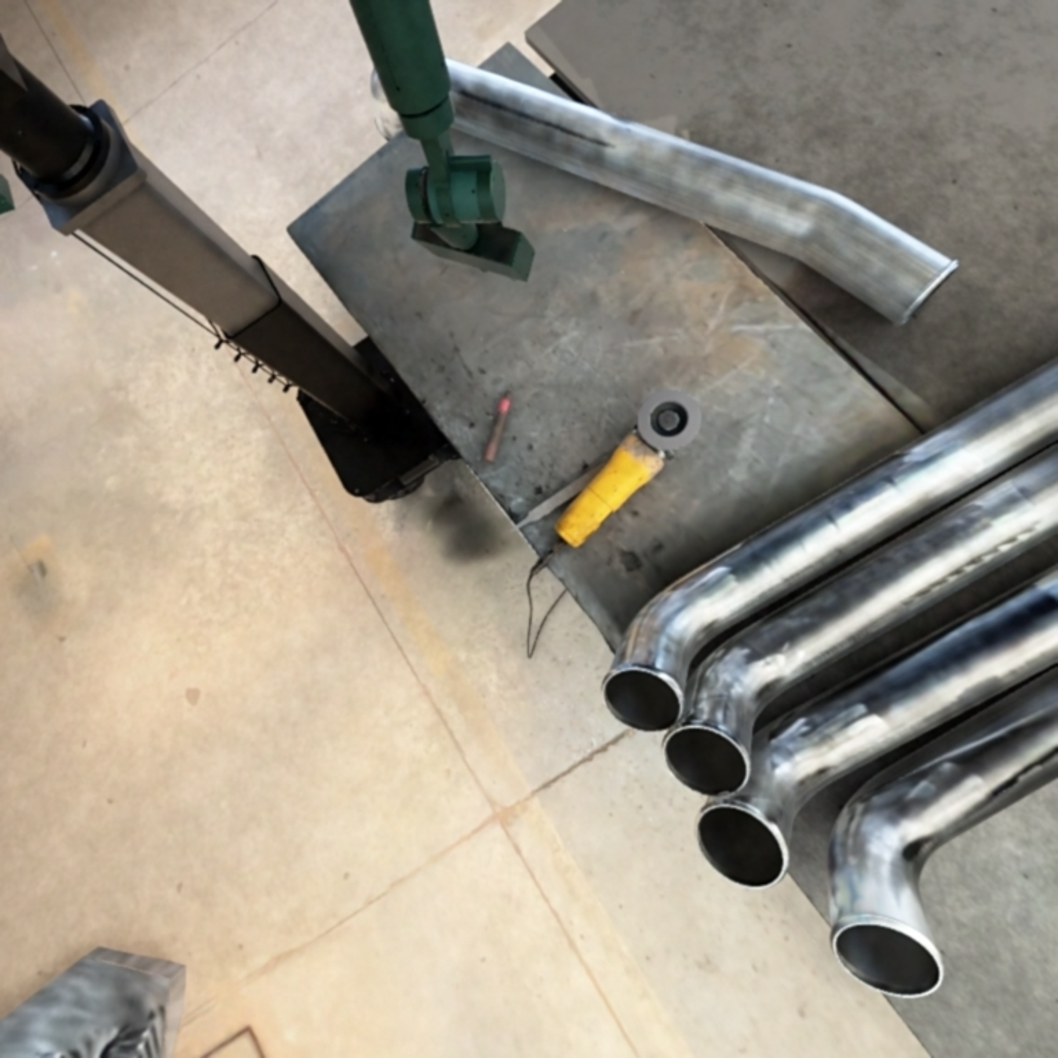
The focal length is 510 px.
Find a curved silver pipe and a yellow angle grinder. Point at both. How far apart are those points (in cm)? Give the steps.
Curved silver pipe: pixel (1014, 641), depth: about 65.3 cm
Yellow angle grinder: pixel (627, 467), depth: about 79.7 cm
Difference across the image: about 52.8 cm
Depth difference = 79.7 - 65.3 = 14.4 cm
Distance = sqrt(difference across the image^2 + depth difference^2) = sqrt(52.8^2 + 14.4^2) = 54.7 cm
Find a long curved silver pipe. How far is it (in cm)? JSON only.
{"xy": [741, 189], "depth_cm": 80.9}
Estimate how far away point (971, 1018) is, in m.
0.688
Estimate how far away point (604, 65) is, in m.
0.987
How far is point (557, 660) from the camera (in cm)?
176.3
